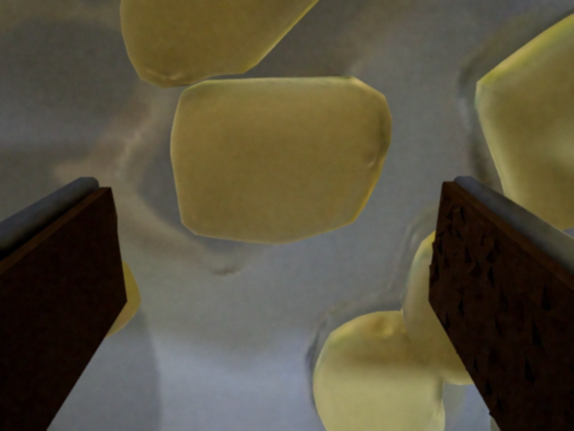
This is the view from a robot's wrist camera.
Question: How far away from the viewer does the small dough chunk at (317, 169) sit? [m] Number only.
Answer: 0.091

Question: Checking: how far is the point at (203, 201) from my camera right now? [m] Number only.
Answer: 0.095

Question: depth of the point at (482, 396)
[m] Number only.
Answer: 0.067

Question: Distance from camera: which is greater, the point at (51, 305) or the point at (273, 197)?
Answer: point at (273, 197)

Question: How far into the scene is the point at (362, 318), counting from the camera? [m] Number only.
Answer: 0.127

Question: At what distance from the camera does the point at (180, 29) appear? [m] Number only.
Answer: 0.080

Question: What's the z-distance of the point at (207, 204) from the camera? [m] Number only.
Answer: 0.095

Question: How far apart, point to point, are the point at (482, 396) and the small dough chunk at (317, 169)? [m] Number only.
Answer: 0.049

